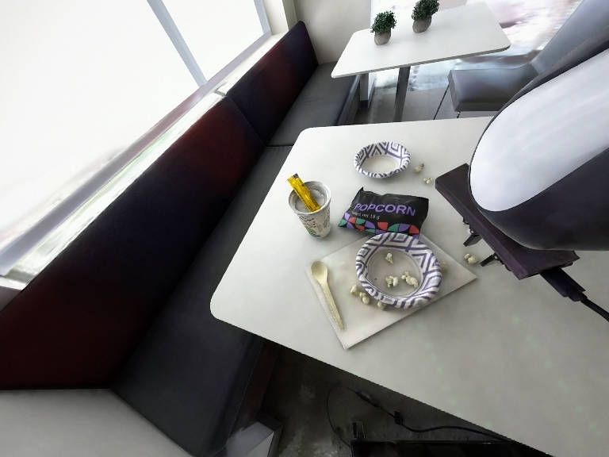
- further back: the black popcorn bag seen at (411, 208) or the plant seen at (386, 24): The plant
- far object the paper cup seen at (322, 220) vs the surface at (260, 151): The surface at (260, 151)
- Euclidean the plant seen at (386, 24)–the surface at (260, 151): 988 millimetres
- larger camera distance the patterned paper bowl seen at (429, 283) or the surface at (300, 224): The surface at (300, 224)
